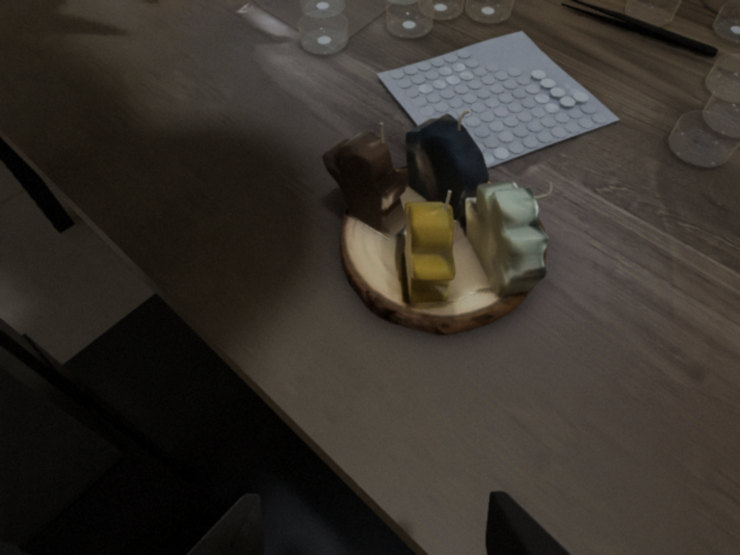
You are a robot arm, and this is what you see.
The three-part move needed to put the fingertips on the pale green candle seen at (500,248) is 60 millimeters to the right, 8 millimeters up and 147 millimeters forward.
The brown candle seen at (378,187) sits 174 millimeters from the gripper's fingertips.
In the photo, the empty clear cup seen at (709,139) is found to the right of the gripper.
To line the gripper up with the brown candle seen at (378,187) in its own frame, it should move 4 millimeters to the right and 32 millimeters up.
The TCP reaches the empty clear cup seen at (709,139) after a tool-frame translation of 218 millimeters to the right, 45 millimeters up and 258 millimeters forward.
